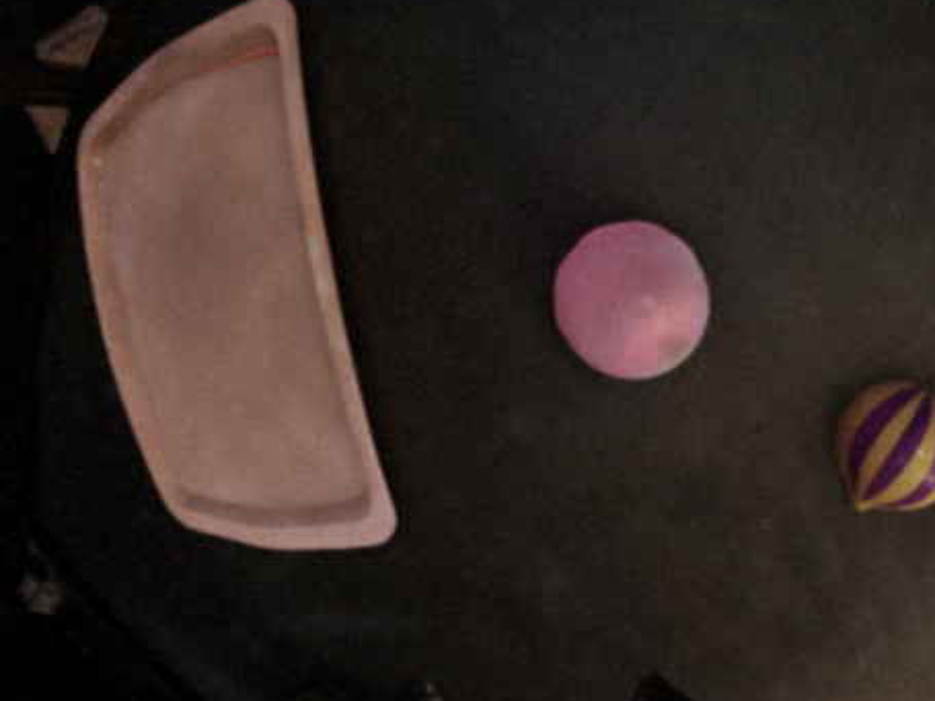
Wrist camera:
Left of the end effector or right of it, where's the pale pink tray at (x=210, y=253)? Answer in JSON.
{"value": "left"}

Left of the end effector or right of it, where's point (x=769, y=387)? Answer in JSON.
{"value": "right"}

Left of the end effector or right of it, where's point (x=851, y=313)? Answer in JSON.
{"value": "right"}

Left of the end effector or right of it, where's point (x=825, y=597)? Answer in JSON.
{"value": "right"}

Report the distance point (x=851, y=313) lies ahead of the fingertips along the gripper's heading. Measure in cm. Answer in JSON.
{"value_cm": 5.2}

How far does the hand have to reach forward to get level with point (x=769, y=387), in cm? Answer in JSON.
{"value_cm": 5.9}

